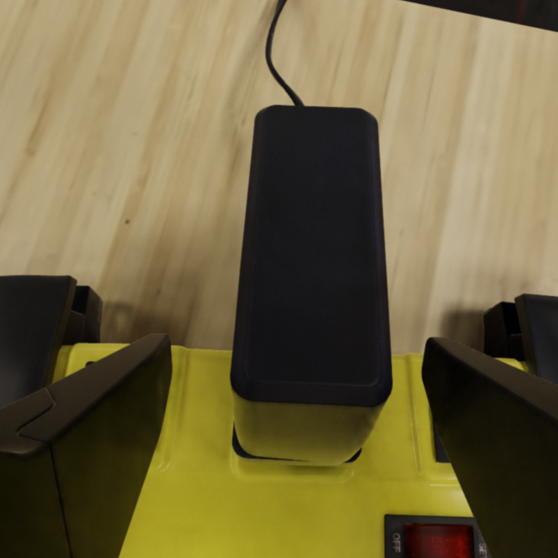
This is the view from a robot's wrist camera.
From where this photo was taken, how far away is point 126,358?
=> 0.090 m
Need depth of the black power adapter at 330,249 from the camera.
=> 0.101 m
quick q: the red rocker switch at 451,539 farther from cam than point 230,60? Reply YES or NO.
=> NO
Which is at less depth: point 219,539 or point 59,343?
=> point 219,539
